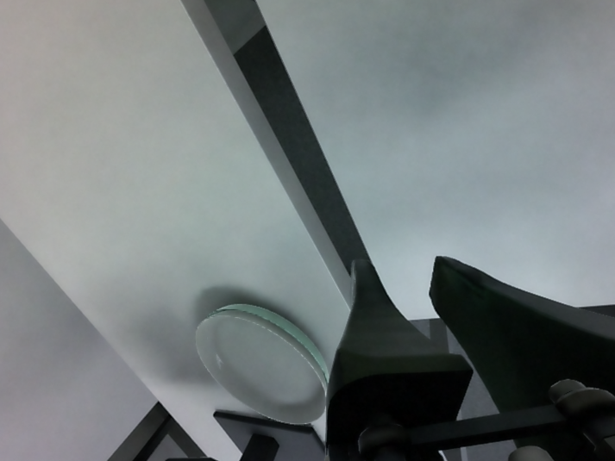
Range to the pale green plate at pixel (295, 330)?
The depth is 276 mm.

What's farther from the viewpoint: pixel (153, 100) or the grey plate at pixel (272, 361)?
The grey plate at pixel (272, 361) is farther.

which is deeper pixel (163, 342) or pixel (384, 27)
Pixel (163, 342) sits farther back.

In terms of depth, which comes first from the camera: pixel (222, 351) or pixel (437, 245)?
Closer: pixel (437, 245)

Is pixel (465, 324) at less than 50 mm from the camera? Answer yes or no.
no

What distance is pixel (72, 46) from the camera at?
It's roughly 234 mm from the lens.

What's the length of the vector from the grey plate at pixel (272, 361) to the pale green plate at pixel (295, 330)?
That's roughly 77 mm.

